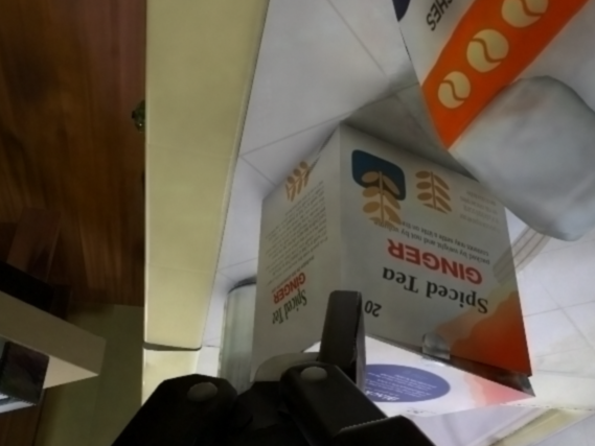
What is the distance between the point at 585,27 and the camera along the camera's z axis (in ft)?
0.471

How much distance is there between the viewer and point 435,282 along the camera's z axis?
36.8 centimetres

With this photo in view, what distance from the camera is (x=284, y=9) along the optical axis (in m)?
0.321

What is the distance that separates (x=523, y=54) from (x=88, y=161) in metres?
1.931

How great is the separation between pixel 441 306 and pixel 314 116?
12.8 cm

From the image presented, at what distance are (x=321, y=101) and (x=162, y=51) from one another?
8.8 centimetres

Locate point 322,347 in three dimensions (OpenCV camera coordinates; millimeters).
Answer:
(5, 24, 132)

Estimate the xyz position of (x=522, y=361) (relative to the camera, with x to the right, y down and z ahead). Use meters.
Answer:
(0.127, 0.078, 0.375)

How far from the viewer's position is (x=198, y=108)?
0.378 metres

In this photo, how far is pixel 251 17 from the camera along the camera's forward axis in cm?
32.1

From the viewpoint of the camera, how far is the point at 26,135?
1.883 meters

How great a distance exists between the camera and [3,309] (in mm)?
517

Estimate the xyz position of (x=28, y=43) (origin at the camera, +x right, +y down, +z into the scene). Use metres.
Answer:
(-0.610, -0.411, 1.595)

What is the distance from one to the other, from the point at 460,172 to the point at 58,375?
373 millimetres

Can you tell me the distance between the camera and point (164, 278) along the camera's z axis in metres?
0.556

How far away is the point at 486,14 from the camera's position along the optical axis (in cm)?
16.3

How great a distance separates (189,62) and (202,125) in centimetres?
4.9
